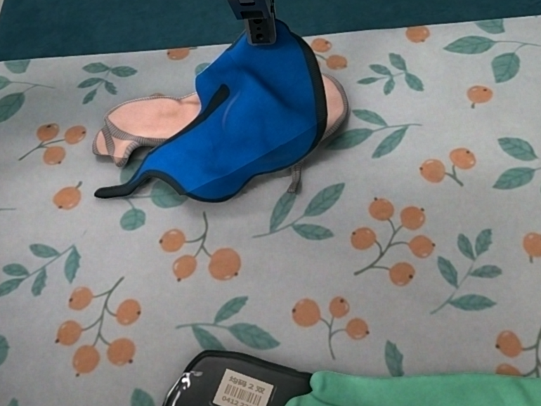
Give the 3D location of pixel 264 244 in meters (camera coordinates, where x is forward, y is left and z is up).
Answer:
(0.544, 0.005, -0.032)

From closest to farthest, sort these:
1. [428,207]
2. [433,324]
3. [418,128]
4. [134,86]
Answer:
1. [433,324]
2. [428,207]
3. [418,128]
4. [134,86]

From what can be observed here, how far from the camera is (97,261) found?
55.1cm

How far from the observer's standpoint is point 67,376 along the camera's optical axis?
496 mm

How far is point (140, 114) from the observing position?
62.9cm

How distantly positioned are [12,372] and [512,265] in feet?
1.230

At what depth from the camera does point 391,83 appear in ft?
2.073

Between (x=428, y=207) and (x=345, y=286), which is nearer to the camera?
(x=345, y=286)

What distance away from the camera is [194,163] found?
56.7 cm

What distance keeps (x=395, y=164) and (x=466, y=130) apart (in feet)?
0.237

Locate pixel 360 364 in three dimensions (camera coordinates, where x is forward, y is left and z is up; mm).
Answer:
(478, -62, -112)

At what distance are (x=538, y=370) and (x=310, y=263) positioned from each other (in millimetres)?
176

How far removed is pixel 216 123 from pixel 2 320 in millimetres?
228

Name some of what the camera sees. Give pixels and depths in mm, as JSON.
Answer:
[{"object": "blue cloth", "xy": [268, 126], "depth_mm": 534}]

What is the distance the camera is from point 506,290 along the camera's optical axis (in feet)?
1.637

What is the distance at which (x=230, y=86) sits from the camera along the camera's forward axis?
56.6 cm

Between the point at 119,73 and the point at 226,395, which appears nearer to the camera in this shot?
the point at 226,395

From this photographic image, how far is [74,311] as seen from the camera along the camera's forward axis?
1.728 ft
